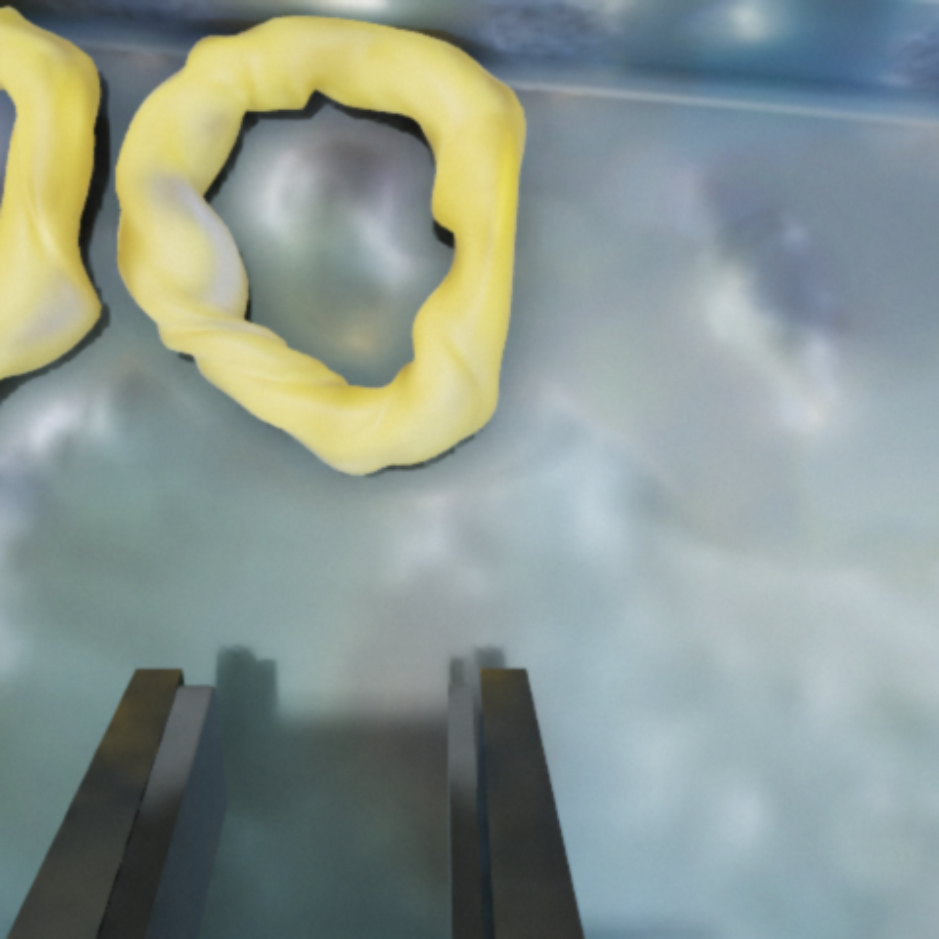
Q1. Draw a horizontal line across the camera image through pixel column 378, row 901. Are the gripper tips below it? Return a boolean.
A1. False.

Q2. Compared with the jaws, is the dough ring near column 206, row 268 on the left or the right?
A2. Left, that's it.

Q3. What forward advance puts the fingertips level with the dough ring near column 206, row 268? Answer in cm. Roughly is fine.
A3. 5 cm along the approach axis.

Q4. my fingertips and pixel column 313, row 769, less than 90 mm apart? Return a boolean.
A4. True

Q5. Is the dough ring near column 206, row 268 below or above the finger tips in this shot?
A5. In the shot, the dough ring near column 206, row 268 is above the finger tips.

